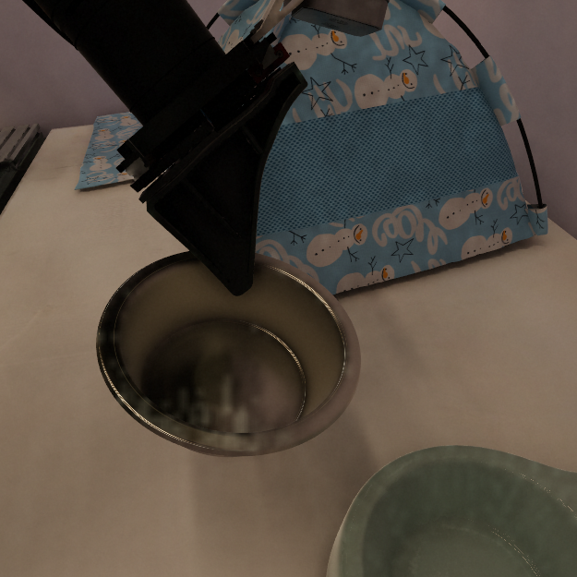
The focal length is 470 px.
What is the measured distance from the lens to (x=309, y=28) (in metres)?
0.43

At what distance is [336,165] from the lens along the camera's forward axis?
0.44 m

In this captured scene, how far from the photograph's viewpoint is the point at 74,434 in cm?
37.2

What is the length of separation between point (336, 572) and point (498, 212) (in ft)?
1.31

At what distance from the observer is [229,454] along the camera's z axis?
19.4 cm

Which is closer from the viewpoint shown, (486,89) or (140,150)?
(140,150)

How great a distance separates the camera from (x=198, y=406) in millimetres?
253

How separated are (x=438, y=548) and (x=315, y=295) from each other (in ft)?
0.55

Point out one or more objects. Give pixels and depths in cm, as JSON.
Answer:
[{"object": "silver metal bowl", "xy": [171, 355], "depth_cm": 27.4}]

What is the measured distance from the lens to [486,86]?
464mm

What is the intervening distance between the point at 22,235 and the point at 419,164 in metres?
0.51

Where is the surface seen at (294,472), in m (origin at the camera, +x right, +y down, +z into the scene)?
(0.005, 0.131, 0.336)

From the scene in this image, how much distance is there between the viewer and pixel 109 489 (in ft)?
1.09

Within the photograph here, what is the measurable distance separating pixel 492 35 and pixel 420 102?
323mm

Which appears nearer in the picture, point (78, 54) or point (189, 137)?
point (189, 137)

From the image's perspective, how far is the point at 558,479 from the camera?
0.27 metres

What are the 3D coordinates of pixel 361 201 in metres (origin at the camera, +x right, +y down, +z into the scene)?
(0.070, -0.084, 0.456)

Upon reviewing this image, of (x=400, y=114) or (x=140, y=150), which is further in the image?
(x=400, y=114)
